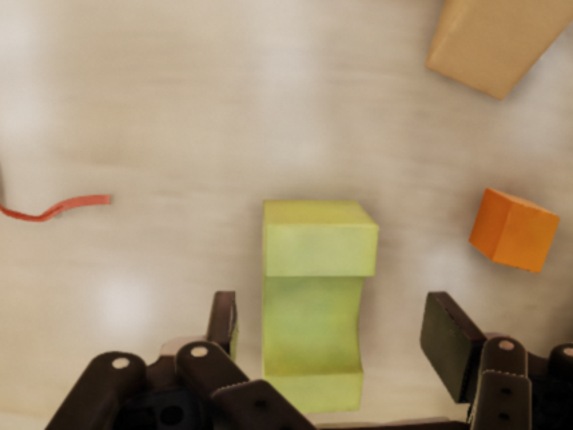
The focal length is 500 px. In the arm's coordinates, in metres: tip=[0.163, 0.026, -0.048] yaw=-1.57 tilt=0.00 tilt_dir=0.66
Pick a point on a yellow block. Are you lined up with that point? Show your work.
Yellow block: pixel (295, 334)
Spot straight below the gripper: (322, 290)
Offset right in the image ≈ -0.010 m
Offset up in the image ≈ -0.018 m
Image right, in the arm's axes = (cos(yaw), sin(yaw)) = (cos(-1.57), sin(-1.57)) = (0.001, -1.000)
Image up, in the arm's axes = (-sin(yaw), cos(yaw)) = (1.000, 0.001)
Move = offset right × image right + offset up × image up = -0.010 × (0.001, -1.000) + (-0.018) × (1.000, 0.001) = (-0.018, 0.010) m
Goal = tip + move = (0.163, 0.026) + (-0.018, 0.010) = (0.145, 0.036) m
Length of the move = √((-0.018)² + 0.010²) = 0.021 m
Lined up (within 0.02 m)? 0.021 ≥ 0.02, so no
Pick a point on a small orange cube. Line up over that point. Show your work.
Small orange cube: pixel (517, 243)
Spot straight below the gripper: (322, 290)
Offset right in the image ≈ 0.077 m
Offset up in the image ≈ 0.021 m
Image right, in the arm's axes = (cos(yaw), sin(yaw)) = (cos(-1.57), sin(-1.57)) = (0.001, -1.000)
Image up, in the arm's axes = (-sin(yaw), cos(yaw)) = (1.000, 0.001)
Move = offset right × image right + offset up × image up = 0.077 × (0.001, -1.000) + 0.021 × (1.000, 0.001) = (0.021, -0.077) m
Goal = tip + move = (0.163, 0.026) + (0.021, -0.077) = (0.184, -0.051) m
Length of the move = √(0.021² + (-0.077)²) = 0.080 m
Lined up before the move (within 0.02 m)? 0.080 ≥ 0.02, so no
